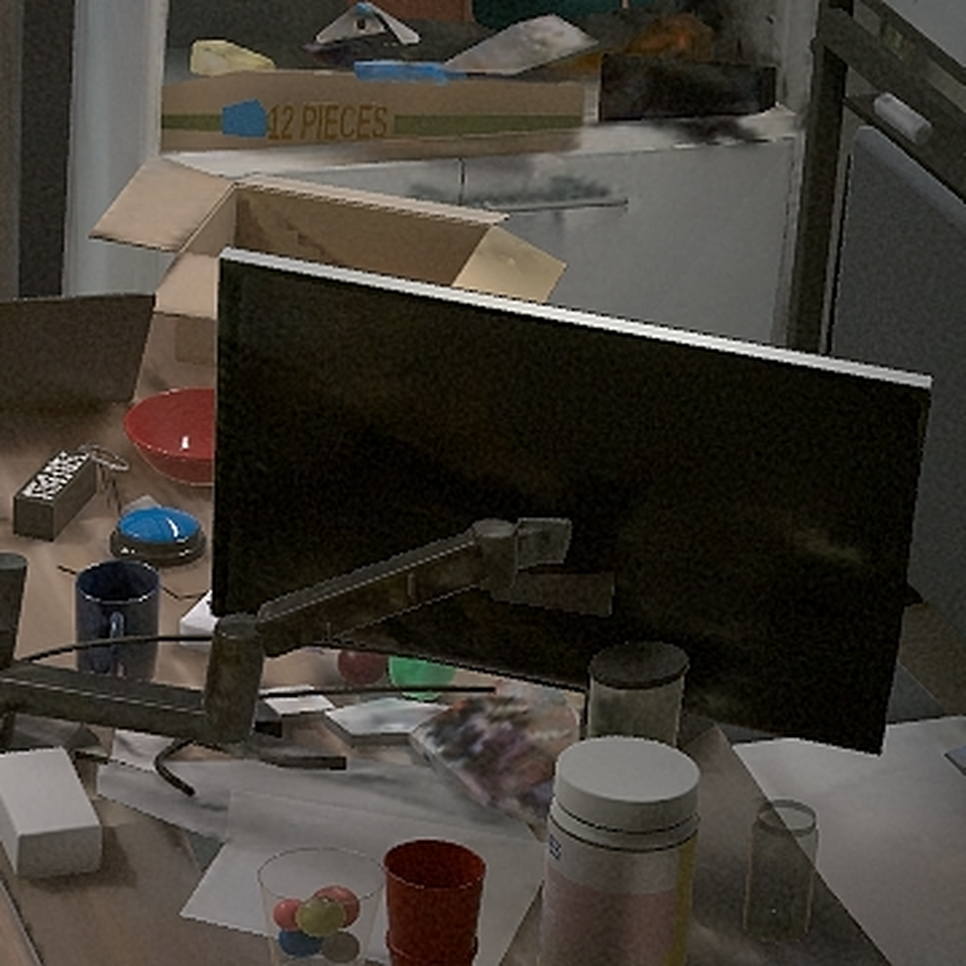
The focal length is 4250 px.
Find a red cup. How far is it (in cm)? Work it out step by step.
Pixel: (414, 870)
Edge pixels: (386, 902), (480, 902)
Apparent size = 480 - 386 = 94 px
Actual size: about 7.5 cm
Distance = focal length * actual size / apparent size = 4250 * 7.5 / 94 = 339.1 cm
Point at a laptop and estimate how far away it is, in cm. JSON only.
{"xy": [49, 352], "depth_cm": 438.2}
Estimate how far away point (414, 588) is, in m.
3.553
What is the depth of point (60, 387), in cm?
444.8
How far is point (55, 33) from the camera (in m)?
5.853
